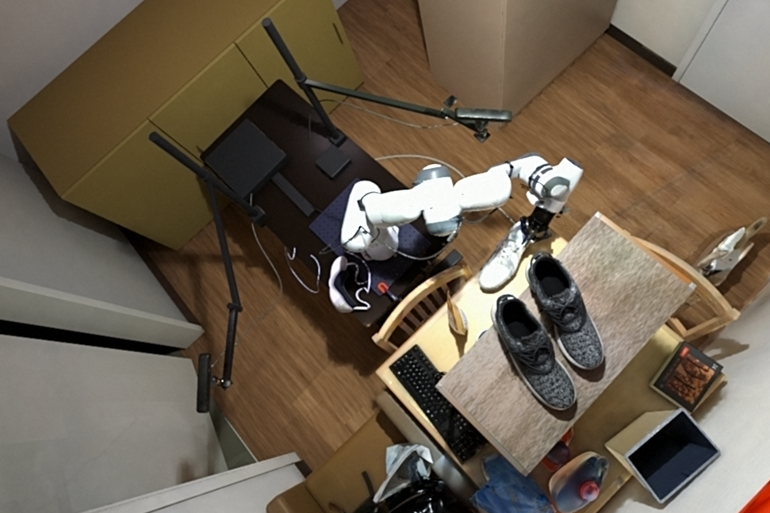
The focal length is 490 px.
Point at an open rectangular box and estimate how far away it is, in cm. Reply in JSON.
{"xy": [653, 441], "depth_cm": 167.8}
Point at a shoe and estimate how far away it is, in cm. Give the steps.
Location: (553, 380)
Edge pixels: (500, 295), (561, 409)
Apparent span = sqrt((561 - 500)**2 + (409 - 295)**2) = 129 px
Real span ~ 29.8 cm
Distance from the camera = focal length * real span / apparent span = 490 * 29.8 / 129 = 113.2 cm
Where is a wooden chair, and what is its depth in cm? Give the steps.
Location: (399, 311)
Edge pixels: (379, 345), (464, 261)
Apparent span = sqrt((464 - 379)**2 + (345 - 261)**2) = 120 px
Real span ~ 45.9 cm
Distance from the camera = focal length * real span / apparent span = 490 * 45.9 / 120 = 187.4 cm
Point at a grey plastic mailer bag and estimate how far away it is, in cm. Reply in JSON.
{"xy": [398, 456], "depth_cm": 198.5}
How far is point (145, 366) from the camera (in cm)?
241.3
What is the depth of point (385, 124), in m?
3.049
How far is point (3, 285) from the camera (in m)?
1.691
